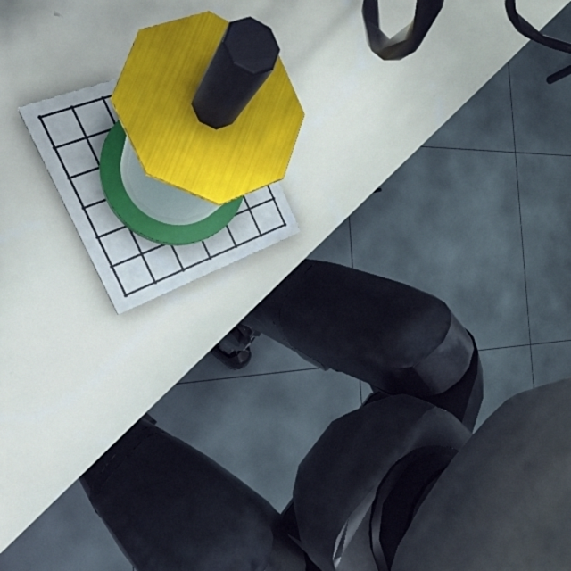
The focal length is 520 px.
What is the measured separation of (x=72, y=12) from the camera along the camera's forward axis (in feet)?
0.831

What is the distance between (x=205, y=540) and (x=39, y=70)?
30.2 cm

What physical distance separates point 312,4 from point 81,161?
162 mm

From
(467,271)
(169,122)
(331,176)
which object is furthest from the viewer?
(467,271)

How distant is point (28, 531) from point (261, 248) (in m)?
0.873

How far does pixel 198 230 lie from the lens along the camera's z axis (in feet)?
0.835

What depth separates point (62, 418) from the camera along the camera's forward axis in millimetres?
242

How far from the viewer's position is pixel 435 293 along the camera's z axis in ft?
4.013

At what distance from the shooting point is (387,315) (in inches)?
17.46

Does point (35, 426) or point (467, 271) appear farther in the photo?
point (467, 271)

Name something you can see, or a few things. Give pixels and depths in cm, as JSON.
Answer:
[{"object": "yellow octagonal utensil", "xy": [217, 98], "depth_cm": 15.5}]

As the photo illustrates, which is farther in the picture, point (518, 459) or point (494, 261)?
point (494, 261)

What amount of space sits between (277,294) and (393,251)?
725 mm

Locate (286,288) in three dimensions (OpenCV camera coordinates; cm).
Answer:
(0.1, 0.3, 51.3)

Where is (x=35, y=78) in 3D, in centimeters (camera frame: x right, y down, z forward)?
(-11.8, -9.8, 24.6)

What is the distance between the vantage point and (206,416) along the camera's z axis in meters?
1.015

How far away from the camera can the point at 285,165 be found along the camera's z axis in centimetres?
18.6

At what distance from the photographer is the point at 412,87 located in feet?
1.057
